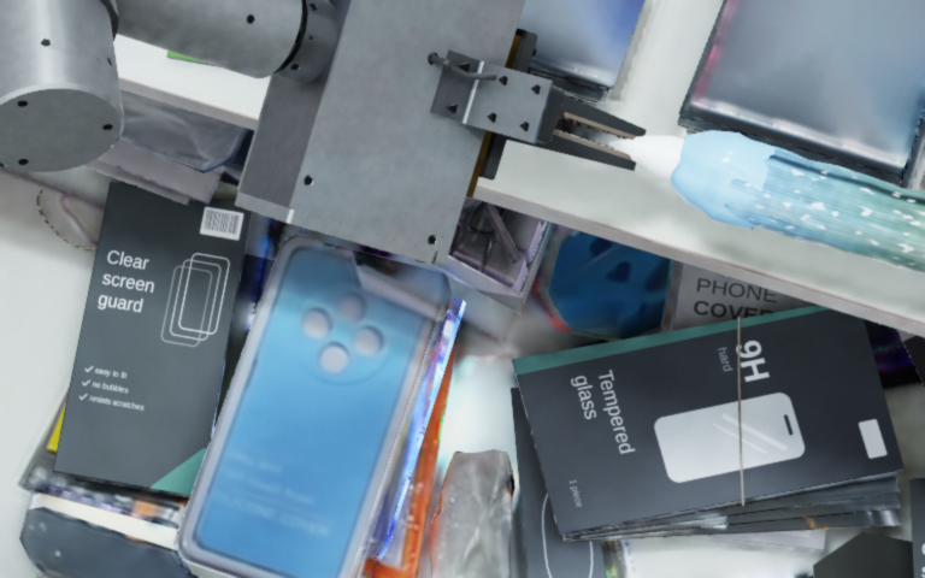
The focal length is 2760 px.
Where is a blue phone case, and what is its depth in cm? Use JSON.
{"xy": [327, 310], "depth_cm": 155.8}
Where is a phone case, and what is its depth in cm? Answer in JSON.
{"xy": [386, 535], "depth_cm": 153.9}
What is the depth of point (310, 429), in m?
1.540
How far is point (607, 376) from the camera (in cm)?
153.6
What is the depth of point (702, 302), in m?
1.563
